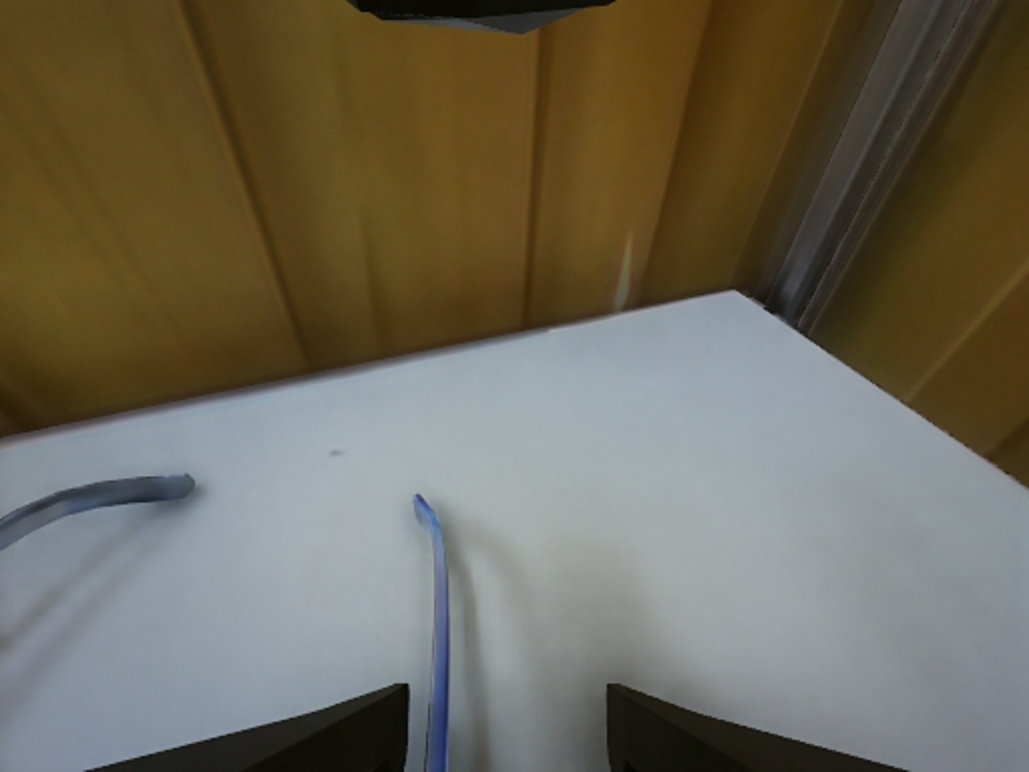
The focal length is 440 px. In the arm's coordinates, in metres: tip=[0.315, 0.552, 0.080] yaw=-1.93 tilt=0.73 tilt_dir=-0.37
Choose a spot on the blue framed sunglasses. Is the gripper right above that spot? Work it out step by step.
Blue framed sunglasses: pixel (21, 527)
Where the gripper would land: (507, 738)
Error right in the image: about -0.135 m
Error up in the image: about 0.041 m
Image right, in the arm's axes = (cos(yaw), sin(yaw)) = (cos(-1.93), sin(-1.93)) = (-0.352, -0.936)
Image up, in the arm's axes = (-sin(yaw), cos(yaw)) = (0.936, -0.352)
Move = error right * image right + error up * image up = -0.135 * (-0.352, -0.936) + 0.041 * (0.936, -0.352) = (0.086, 0.112) m
New position = tip + move = (0.315, 0.552) + (0.086, 0.112) = (0.401, 0.664) m
Length of the move = sqrt(0.086^2 + 0.112^2) = 0.141 m
Lined up (within 0.02 m)? 0.141 >= 0.02, so no
